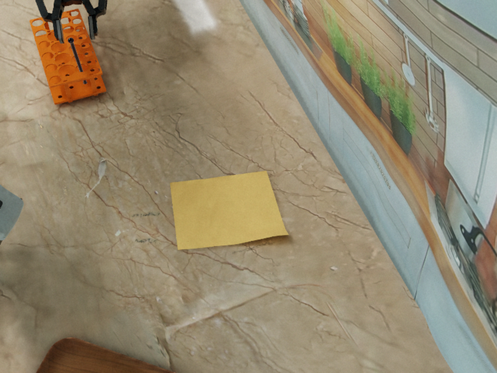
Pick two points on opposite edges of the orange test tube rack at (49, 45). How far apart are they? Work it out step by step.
Real size ≈ 9.8 cm
Opposite edges: (42, 64), (93, 48)
Size in the image = √((93 - 42)² + (64 - 48)²) = 53 px
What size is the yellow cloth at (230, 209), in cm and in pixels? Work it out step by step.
Real size ≈ 16.9 cm
Opposite edges: (174, 217), (276, 204)
Size in the image = √((276 - 174)² + (217 - 204)²) = 103 px
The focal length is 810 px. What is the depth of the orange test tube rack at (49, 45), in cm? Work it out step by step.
Depth = focal length × real size / size in the image = 810 × 9.8 / 53 = 149.8 cm
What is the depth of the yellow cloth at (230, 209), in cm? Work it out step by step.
Depth = focal length × real size / size in the image = 810 × 16.9 / 103 = 132.9 cm
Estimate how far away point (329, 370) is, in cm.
114.2
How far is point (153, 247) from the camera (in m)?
1.290
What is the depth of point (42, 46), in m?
1.600
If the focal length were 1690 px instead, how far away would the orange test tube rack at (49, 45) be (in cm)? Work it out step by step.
Depth = focal length × real size / size in the image = 1690 × 9.8 / 53 = 312.5 cm
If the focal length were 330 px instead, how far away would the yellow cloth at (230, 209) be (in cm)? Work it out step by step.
Depth = focal length × real size / size in the image = 330 × 16.9 / 103 = 54.1 cm
